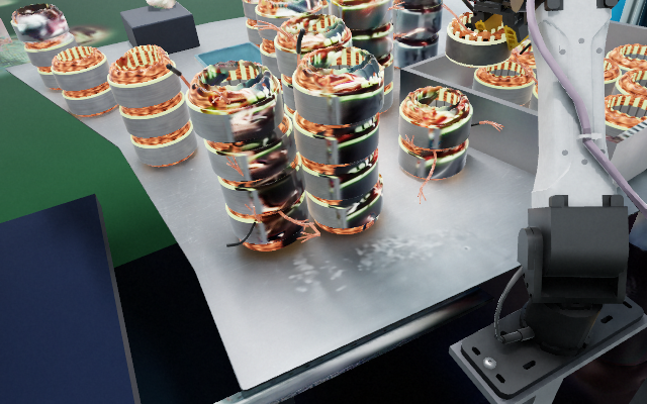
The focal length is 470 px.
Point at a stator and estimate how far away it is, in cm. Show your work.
Position in the image: (360, 181)
Edges: (304, 177), (379, 172)
Apparent size = sqrt((379 - 304)^2 + (177 - 172)^2) = 75 px
Actual size: about 10.3 cm
Distance = focal length * actual size / apparent size = 470 * 10.3 / 75 = 64.5 cm
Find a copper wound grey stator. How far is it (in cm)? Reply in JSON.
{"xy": [486, 46], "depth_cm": 75.9}
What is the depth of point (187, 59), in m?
1.26
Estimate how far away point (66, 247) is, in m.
1.39
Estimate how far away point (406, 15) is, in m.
1.00
